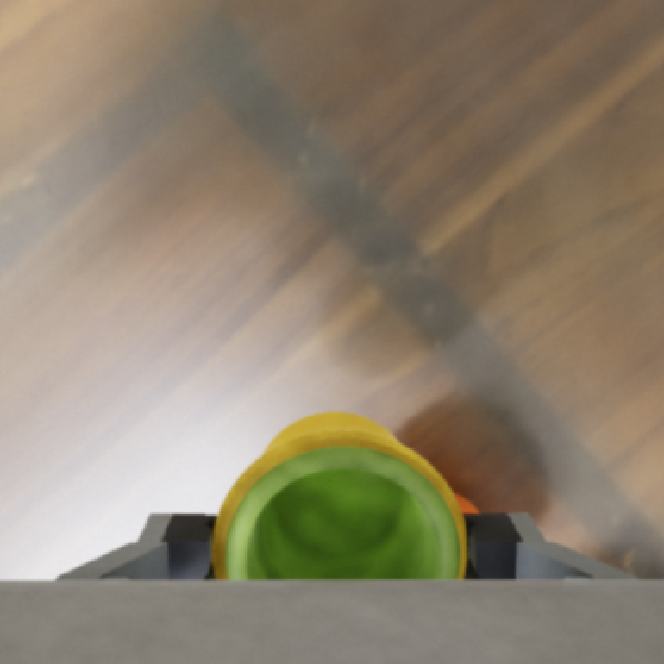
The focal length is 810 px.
Q1. Does the yellow stacking cup near (366,435) or pixel (64,373) sit farther from the camera? Reply in plain English.
A1. I'd go with pixel (64,373).

Q2. What depth would a depth sensor at the camera report for pixel (632,418)? No need to be exact. Reply in plain English.
A2. Looks like 27cm.

Q3. Let me know the depth of pixel (321,540). No need to be exact. Reply in plain English.
A3. The camera is 21cm from pixel (321,540).

Q4. Would you say pixel (545,344) sits under 19cm away from the camera? True or false?
A4. False

Q5. How far does the yellow stacking cup near (366,435) sit from pixel (83,644)? No need to be exact. Reply in plain English.
A5. I'd say 8cm.

Q6. Please tell me the depth of pixel (31,564) as seen from the camera. No need to be exact. Reply in plain English.
A6. Pixel (31,564) sits about 28cm away.

Q7. What's the distance from my viewpoint to pixel (83,644)? No need to be exact. Reply in plain English.
A7. Depth: 11cm.

